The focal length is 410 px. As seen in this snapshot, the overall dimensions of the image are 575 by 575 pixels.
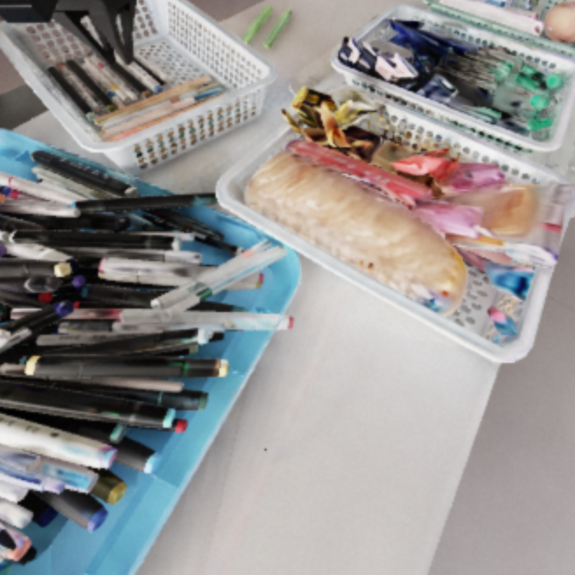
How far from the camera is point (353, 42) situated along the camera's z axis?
1.626 ft

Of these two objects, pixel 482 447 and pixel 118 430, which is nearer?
pixel 118 430

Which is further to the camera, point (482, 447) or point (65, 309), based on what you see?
point (482, 447)

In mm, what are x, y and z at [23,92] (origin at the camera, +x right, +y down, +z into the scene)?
(-576, -468, 1013)

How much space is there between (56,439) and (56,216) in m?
0.233

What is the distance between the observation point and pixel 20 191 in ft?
1.748

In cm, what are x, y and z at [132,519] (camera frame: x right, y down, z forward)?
(-10.1, 15.9, 39.9)

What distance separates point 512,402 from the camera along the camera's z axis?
30.87 inches

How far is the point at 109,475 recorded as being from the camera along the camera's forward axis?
392 mm

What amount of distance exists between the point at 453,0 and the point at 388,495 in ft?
2.534

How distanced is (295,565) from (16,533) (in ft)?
0.623

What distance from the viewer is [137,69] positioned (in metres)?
0.650

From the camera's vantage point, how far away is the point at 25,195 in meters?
0.528

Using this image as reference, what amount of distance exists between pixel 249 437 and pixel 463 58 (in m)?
0.565

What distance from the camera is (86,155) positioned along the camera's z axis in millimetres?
590

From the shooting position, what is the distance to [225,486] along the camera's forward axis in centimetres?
40.2

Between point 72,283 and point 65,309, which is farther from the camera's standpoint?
point 72,283
